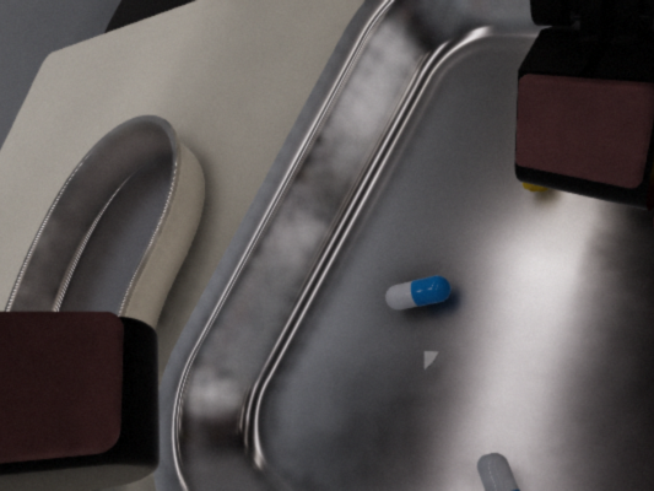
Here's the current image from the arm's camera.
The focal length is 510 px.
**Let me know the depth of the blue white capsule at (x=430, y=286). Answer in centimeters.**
14.1 centimeters

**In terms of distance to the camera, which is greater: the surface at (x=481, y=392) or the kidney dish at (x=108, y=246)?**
the kidney dish at (x=108, y=246)

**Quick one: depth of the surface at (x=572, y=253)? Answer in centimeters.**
13.1 centimeters

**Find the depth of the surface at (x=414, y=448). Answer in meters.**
0.137 meters

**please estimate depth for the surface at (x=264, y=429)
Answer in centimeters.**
16.8 centimeters

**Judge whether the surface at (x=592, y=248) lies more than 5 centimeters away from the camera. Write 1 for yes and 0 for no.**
1

